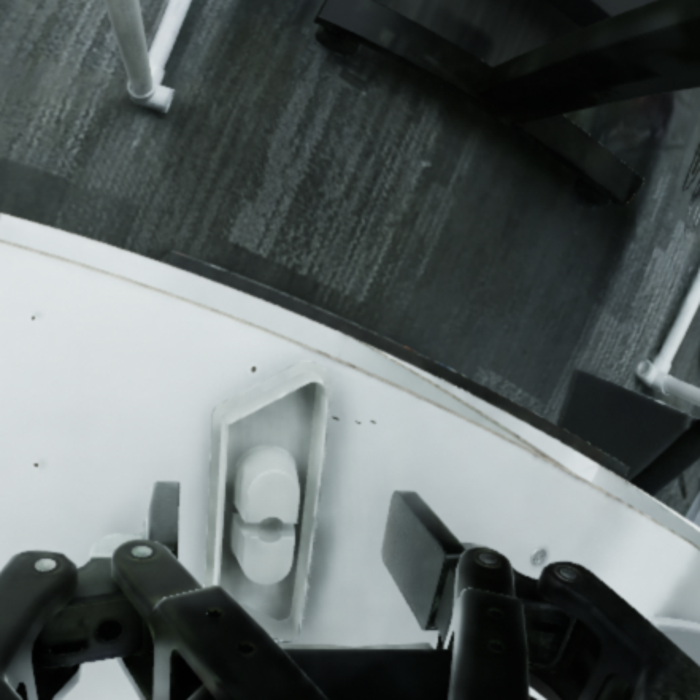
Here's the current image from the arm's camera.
### Give me the range from the camera to pixel (29, 540). Write numbers in words.
Seventeen centimetres

### Tell me the distance from the viewpoint to pixel (576, 338). Write numbers in words.
One hundred twenty centimetres

### depth check: pixel (559, 319) vs pixel (469, 607), which is farther
Pixel (559, 319)

### Pixel (388, 426) or pixel (488, 124): which one is farther away from the camera?
Pixel (488, 124)

### I'd like the distance from the camera to pixel (27, 269). Write numbers in words.
Sixteen centimetres

### So how far is pixel (488, 124) from pixel (388, 426)? Write numbers in words.
One hundred two centimetres

### Compute the norm of the vector from pixel (27, 269) to pixel (29, 540). Write numbers in words.
Nine centimetres

